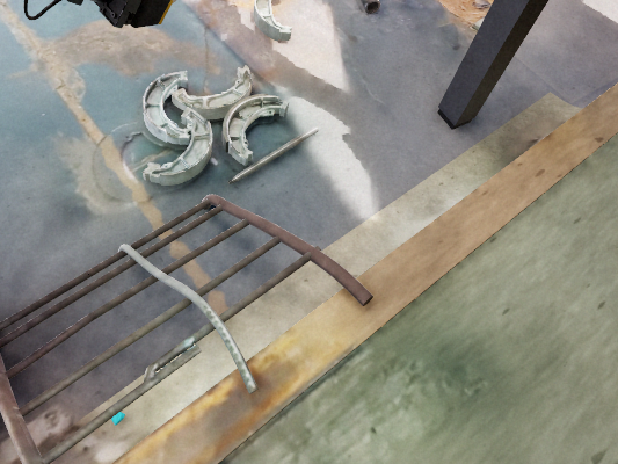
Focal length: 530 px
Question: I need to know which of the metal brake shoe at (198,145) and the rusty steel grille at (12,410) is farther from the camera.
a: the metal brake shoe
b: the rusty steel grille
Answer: a

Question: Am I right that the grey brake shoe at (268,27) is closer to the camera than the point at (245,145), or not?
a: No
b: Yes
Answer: a

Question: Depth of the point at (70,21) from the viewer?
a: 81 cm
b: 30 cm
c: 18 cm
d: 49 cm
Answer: a

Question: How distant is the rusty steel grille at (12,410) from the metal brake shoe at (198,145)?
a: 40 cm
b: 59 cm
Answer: a

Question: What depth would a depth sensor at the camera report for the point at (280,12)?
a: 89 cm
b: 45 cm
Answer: a

